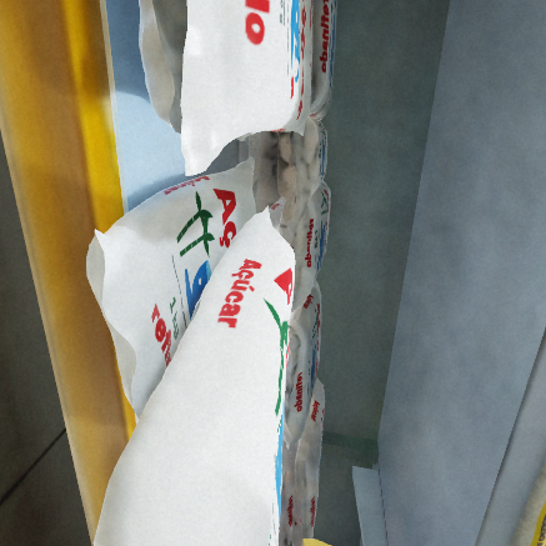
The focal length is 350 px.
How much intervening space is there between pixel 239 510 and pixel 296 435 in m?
0.442

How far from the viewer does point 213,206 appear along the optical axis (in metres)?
0.244

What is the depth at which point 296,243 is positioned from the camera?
0.403 metres

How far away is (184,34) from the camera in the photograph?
0.144 metres

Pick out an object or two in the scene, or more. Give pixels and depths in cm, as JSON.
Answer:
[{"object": "white sugar bag", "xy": [194, 532], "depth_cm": 8.3}]

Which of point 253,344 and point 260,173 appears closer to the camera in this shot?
point 253,344

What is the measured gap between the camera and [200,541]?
82 mm

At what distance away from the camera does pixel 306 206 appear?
396 mm

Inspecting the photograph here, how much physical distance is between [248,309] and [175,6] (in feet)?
0.425

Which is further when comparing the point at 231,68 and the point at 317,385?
the point at 317,385

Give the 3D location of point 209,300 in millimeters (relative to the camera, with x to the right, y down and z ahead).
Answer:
(-31, 13, 163)

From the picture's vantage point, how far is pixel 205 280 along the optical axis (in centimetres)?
24.3

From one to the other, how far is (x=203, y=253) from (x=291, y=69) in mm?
122

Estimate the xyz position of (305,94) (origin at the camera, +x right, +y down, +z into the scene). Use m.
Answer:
(0.023, -0.138, 0.271)

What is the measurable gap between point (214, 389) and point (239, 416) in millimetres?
12

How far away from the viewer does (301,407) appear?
49.6 cm

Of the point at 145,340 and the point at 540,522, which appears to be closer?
the point at 145,340

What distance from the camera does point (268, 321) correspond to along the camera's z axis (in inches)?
6.05
